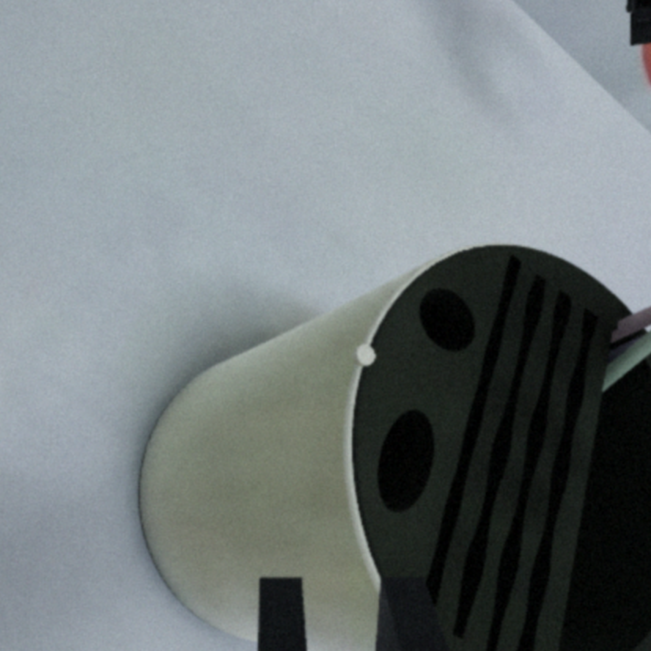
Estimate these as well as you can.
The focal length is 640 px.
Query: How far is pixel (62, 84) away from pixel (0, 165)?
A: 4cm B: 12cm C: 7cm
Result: C
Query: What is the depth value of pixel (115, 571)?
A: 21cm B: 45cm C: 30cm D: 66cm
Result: C
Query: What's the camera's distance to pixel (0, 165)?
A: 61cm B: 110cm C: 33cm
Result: C
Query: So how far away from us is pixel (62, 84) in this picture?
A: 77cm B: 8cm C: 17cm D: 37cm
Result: D
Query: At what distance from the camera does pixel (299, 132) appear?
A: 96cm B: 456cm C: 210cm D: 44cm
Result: D
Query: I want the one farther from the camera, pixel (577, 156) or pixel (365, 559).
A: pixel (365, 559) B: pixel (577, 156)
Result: B
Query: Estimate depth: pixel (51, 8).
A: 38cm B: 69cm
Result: A
